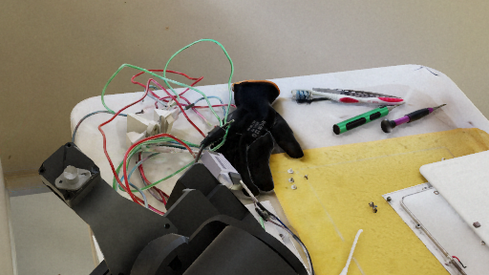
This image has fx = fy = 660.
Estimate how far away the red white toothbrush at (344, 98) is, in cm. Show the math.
Real size ≈ 16.5 cm
Endpoints: (291, 93), (399, 104)
Apparent size = √((399 - 291)² + (104 - 93)²) = 109 px
Depth = focal length · real size / apparent size = 660 · 16.5 / 109 = 99.9 cm
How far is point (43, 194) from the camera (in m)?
1.833
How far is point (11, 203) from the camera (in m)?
1.798
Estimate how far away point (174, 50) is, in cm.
164.5
